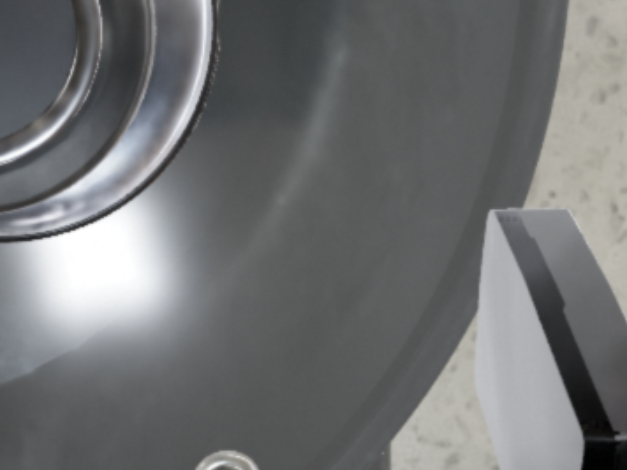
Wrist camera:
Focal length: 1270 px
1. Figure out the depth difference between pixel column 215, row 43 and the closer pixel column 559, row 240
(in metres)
0.054
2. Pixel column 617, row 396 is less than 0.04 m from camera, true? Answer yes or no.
No
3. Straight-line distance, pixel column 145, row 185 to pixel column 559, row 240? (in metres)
0.074
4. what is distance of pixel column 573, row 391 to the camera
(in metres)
0.098
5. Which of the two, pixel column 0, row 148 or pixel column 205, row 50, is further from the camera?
pixel column 205, row 50
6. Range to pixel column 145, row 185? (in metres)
0.177
